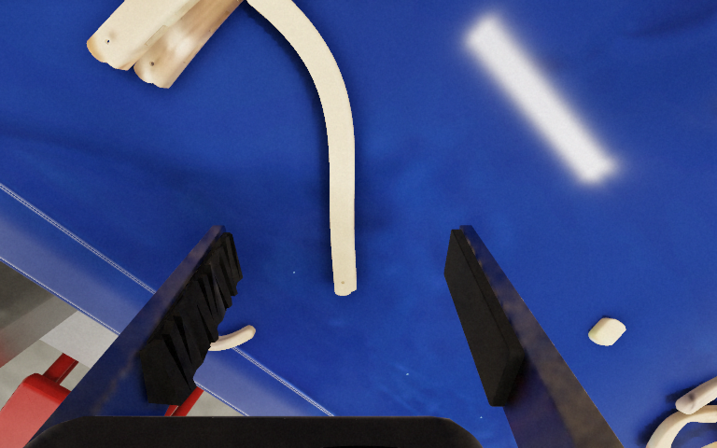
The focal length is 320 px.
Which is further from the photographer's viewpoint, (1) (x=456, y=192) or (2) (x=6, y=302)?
(2) (x=6, y=302)

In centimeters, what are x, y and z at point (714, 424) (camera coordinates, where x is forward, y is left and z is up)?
(19.5, -21.4, -12.0)

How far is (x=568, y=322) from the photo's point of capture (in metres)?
0.169

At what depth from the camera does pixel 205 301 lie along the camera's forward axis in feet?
0.287

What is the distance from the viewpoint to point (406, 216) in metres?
0.148

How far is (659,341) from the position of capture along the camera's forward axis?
0.568ft

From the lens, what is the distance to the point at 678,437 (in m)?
0.199

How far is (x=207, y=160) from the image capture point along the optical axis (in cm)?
13.9

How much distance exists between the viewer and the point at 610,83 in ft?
0.423

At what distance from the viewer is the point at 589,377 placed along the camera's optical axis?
0.597 ft

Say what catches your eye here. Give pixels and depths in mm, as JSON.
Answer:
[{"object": "beige curved bar", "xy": [340, 141], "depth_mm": 127}, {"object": "beige hook", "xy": [702, 398], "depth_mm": 179}]

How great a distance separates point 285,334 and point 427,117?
12.8cm

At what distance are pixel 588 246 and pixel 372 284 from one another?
0.104 meters

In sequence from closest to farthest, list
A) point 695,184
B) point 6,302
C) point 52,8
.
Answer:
1. point 52,8
2. point 695,184
3. point 6,302

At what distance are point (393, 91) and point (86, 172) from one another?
0.447 ft

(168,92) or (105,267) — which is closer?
(168,92)

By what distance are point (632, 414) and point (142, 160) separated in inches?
11.65

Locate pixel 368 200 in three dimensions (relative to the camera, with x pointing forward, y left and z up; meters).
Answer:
(0.146, -0.004, 0.011)
